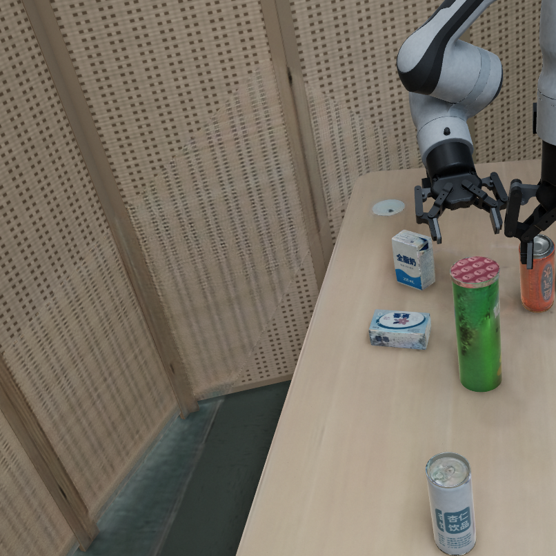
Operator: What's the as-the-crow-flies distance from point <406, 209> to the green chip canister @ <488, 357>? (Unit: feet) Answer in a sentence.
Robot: distance from point <406, 209> to the green chip canister @ <488, 357> is roughly 2.1 feet
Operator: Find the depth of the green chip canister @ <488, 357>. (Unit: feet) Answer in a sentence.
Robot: The image puts the green chip canister @ <488, 357> at a depth of 3.4 feet.
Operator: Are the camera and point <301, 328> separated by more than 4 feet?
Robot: Yep.
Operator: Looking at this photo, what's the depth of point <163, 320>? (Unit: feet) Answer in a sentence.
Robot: In camera coordinates, point <163, 320> has a depth of 6.9 feet.
